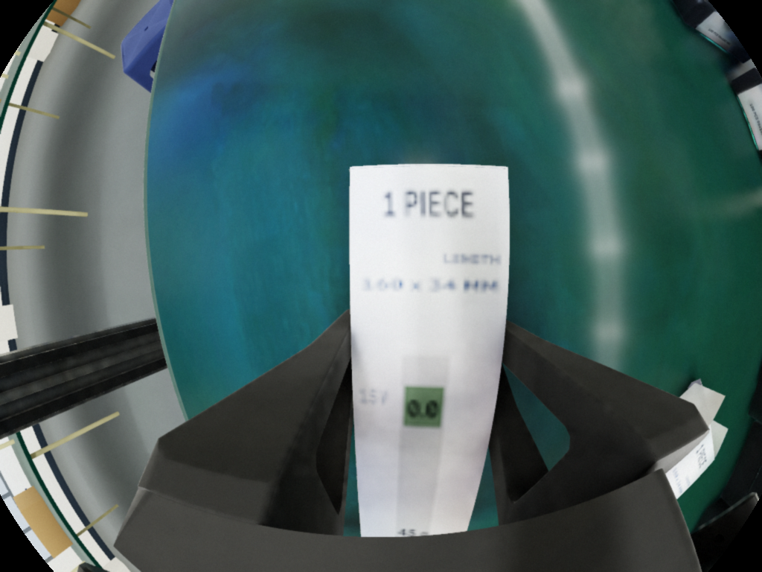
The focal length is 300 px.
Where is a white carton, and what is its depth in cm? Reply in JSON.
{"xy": [411, 469], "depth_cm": 8.4}
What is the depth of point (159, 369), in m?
0.449
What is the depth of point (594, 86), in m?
0.113
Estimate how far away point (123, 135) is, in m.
1.050
